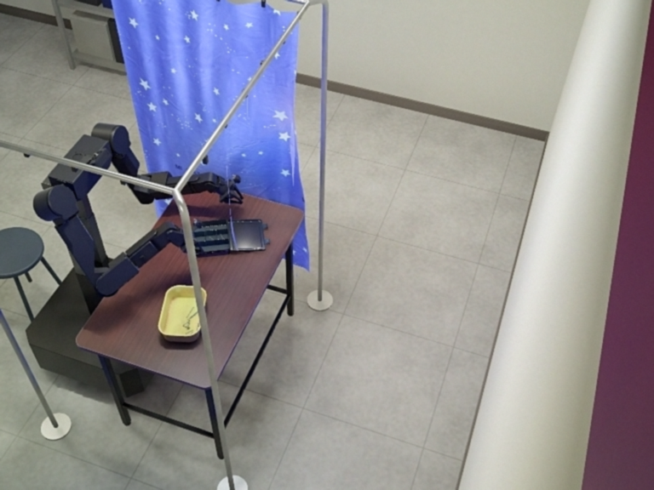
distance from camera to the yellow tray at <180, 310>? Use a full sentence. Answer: From the lens, the yellow tray at <180, 310> is about 10.4 feet away.
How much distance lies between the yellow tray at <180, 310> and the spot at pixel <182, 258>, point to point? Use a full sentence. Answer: Measured in 3D, the distance from the yellow tray at <180, 310> to the spot at pixel <182, 258> is 0.9 feet.
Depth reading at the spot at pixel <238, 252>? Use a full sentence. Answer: The spot at pixel <238, 252> is at a depth of 11.1 feet.
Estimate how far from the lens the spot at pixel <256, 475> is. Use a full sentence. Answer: The picture puts the spot at pixel <256, 475> at a depth of 11.4 feet.
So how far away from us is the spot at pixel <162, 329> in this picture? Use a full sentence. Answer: Measured from the camera, the spot at pixel <162, 329> is 10.1 feet away.
